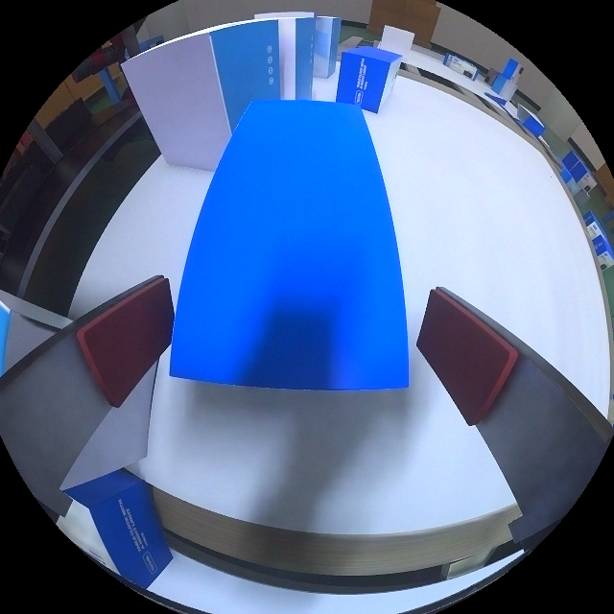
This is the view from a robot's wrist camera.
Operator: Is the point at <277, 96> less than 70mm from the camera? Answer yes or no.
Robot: no
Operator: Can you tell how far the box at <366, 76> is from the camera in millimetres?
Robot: 204mm
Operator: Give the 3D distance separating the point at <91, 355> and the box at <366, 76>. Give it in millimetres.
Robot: 409mm
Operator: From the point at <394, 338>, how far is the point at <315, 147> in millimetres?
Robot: 88mm
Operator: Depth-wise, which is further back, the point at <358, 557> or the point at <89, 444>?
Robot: the point at <358, 557>
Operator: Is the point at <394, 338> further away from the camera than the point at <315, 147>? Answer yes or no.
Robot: no
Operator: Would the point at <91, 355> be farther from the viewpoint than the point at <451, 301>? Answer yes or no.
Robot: no
